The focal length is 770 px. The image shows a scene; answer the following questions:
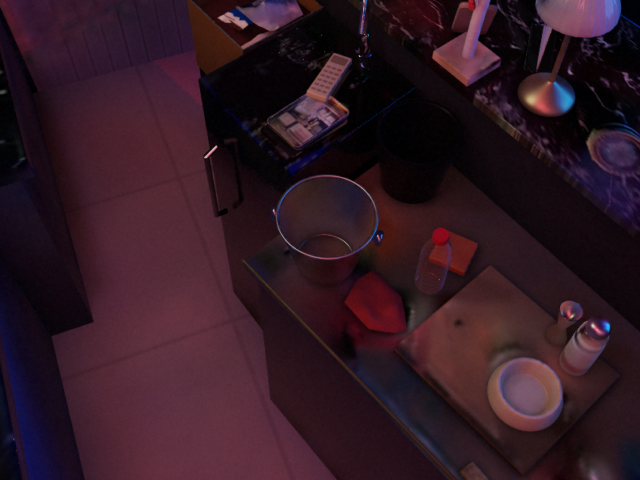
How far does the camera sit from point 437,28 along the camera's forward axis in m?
1.634

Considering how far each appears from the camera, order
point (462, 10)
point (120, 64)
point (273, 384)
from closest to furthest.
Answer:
1. point (462, 10)
2. point (273, 384)
3. point (120, 64)

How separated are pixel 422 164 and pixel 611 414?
587mm

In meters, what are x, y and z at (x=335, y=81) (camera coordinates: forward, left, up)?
(1.632, -0.032, 0.334)

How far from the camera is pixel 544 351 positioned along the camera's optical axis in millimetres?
1493

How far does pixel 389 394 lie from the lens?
57.27 inches

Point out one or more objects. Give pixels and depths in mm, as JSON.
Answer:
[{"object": "menu stand", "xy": [539, 54], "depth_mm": 1580}, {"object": "chopping board", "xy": [478, 315], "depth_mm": 1534}, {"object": "mushroom-shaped lamp", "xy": [566, 0], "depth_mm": 1282}, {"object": "black bucket", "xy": [410, 153], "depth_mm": 1754}, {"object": "silver ice bucket", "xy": [322, 255], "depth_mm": 1615}, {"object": "red folded cloth", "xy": [371, 307], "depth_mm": 1535}]

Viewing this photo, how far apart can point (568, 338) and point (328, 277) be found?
0.479m

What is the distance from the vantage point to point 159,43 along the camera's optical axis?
2.973 metres

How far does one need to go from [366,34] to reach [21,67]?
1668 millimetres

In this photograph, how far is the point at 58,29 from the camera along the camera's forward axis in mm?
2746

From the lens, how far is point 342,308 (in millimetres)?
1552

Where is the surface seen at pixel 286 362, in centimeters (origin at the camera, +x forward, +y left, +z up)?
(188.4, 8.1, -29.8)

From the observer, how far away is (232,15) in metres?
1.763

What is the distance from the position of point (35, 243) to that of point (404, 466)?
1097mm

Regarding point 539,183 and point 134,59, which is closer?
point 539,183

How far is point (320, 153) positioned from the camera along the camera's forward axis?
1561 mm

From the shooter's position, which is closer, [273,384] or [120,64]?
[273,384]
